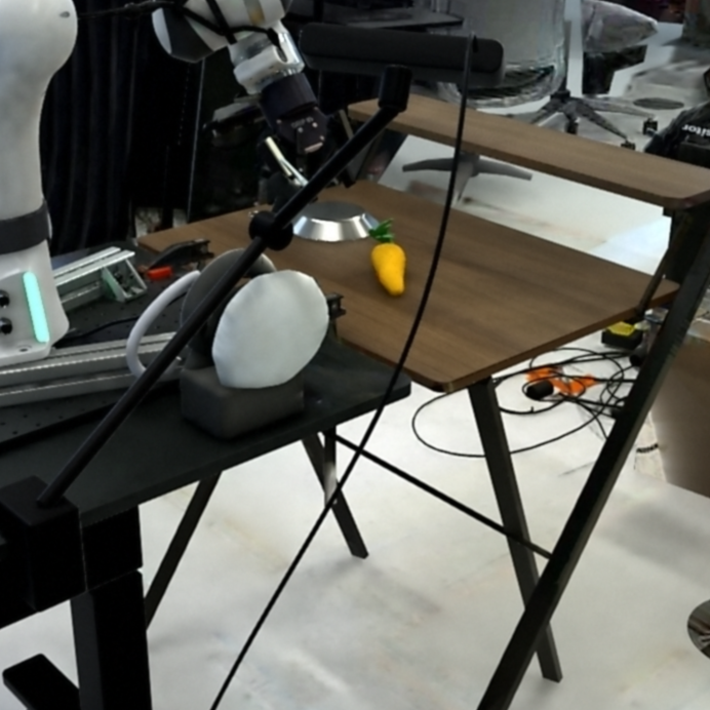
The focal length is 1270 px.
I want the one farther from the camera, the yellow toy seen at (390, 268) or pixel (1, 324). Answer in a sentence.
Between the yellow toy seen at (390, 268) and pixel (1, 324), the greater distance from the camera belongs to the yellow toy seen at (390, 268).
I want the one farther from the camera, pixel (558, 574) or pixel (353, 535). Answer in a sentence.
Between pixel (558, 574) and pixel (353, 535), the greater distance from the camera belongs to pixel (353, 535).
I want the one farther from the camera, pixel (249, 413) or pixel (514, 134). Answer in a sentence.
Between pixel (249, 413) and pixel (514, 134), the greater distance from the camera belongs to pixel (514, 134).
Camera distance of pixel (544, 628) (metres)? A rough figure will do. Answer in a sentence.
The z-distance from the camera to pixel (544, 628) is 1.6 meters.
